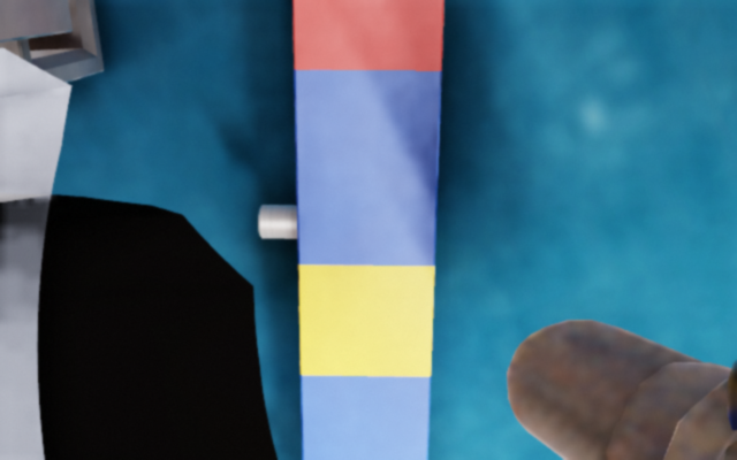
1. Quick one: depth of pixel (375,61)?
104 mm
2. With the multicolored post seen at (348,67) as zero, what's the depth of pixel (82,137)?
24 mm
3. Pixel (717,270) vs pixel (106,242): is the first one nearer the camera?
no
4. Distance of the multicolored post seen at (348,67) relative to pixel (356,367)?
45 mm
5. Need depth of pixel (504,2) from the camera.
121 mm
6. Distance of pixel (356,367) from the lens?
118 mm
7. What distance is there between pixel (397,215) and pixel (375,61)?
22 mm
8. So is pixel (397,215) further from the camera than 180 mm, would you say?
no
